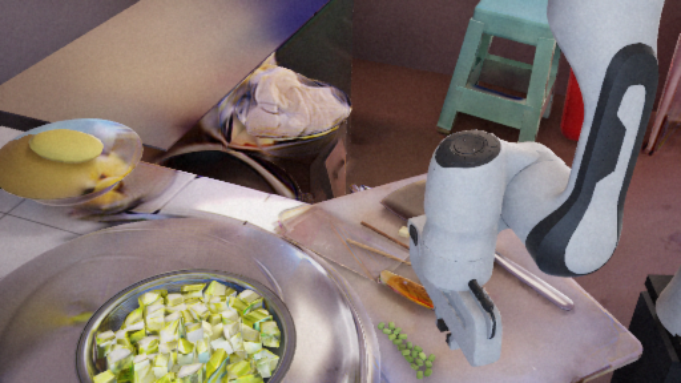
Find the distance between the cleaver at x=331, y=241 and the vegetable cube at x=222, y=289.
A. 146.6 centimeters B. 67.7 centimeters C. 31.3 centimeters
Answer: C
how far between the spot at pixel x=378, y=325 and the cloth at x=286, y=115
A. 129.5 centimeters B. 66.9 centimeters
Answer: B
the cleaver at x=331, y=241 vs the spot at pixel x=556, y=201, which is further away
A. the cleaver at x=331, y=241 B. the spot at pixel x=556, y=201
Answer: A
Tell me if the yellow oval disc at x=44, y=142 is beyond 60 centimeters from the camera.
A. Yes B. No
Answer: A
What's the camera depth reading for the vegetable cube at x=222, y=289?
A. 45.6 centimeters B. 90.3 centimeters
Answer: B
